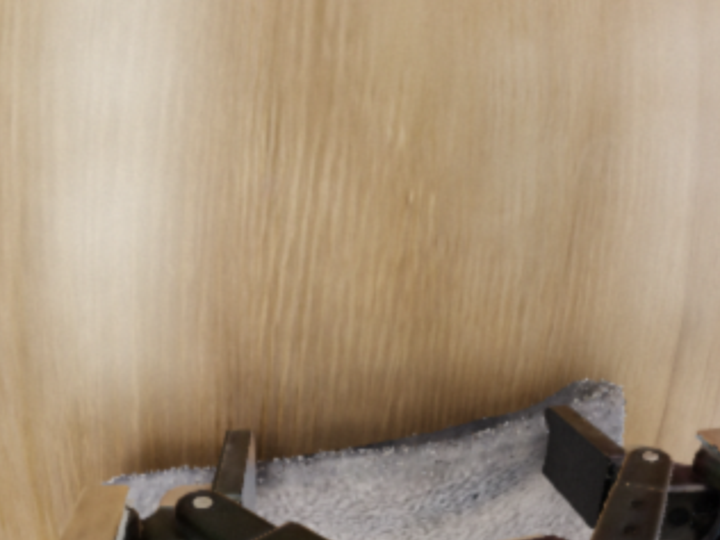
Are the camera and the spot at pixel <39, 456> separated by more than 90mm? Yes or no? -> yes
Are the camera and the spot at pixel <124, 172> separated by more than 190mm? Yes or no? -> no
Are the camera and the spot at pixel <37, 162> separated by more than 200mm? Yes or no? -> no
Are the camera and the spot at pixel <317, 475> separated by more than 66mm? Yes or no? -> yes
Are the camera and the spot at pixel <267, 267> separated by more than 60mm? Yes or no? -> yes
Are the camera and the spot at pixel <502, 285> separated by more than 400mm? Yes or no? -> no
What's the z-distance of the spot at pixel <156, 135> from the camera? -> approx. 141mm
